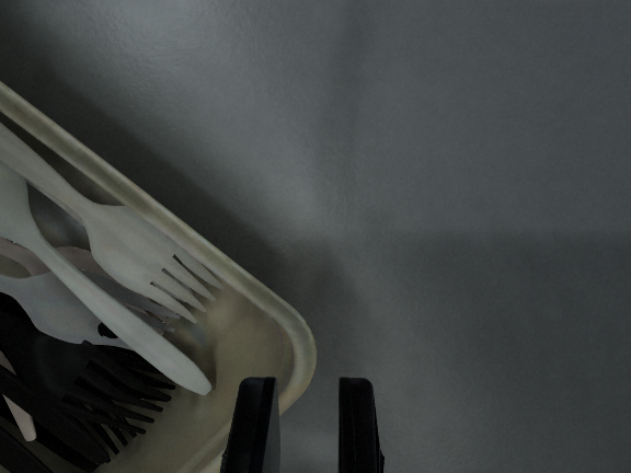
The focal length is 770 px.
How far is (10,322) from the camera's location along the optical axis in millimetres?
286

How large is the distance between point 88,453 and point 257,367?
0.261 feet

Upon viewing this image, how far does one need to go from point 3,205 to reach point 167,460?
11.1 centimetres

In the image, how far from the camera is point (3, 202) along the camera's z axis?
27.0 centimetres

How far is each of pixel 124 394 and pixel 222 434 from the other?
43 mm

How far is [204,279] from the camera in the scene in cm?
28.8

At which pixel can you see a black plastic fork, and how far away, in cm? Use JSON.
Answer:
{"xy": [27, 350], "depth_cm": 28.4}

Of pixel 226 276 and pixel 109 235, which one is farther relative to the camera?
pixel 109 235

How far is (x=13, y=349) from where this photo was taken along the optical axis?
0.937 feet

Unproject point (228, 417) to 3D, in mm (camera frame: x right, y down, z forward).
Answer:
(-31, 65, 277)

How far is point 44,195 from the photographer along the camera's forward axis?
0.940ft

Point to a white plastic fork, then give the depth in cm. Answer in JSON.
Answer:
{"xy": [119, 252], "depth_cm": 27.8}

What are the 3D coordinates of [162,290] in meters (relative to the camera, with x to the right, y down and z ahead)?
(-0.055, 0.020, 0.281)

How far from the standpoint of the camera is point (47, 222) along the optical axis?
29.1 cm

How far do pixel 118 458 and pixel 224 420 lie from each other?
0.067 metres

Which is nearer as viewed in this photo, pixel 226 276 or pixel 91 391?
pixel 226 276

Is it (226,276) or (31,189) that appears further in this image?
(31,189)

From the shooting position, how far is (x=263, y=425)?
0.448 feet

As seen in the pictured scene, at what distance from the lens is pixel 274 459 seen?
14.7 centimetres
